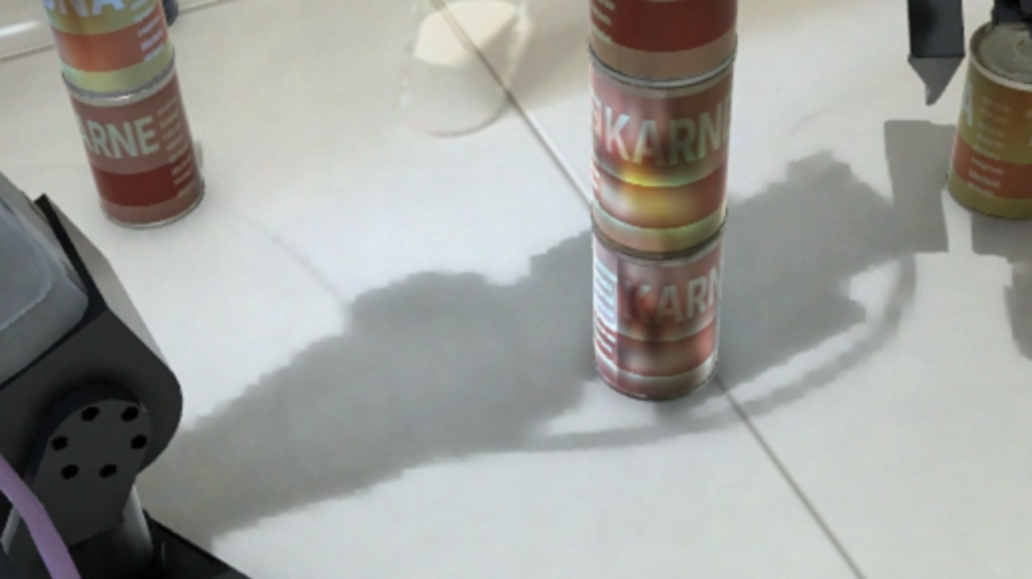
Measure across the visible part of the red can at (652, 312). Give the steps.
Physical size ≈ 5.1 cm
Opposite edges: (593, 313), (719, 311)
Size in pixels = √((719 - 593)² + (313 - 311)²) = 126 px
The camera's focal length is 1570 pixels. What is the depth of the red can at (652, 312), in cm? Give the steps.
Distance = focal length · physical size / size in pixels = 1570 · 5.1 / 126 = 63.5 cm
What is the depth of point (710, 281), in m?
0.624
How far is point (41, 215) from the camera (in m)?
0.506
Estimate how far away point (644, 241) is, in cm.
60.2
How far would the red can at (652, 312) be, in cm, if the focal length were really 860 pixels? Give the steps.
Distance = focal length · physical size / size in pixels = 860 · 5.1 / 126 = 34.8 cm
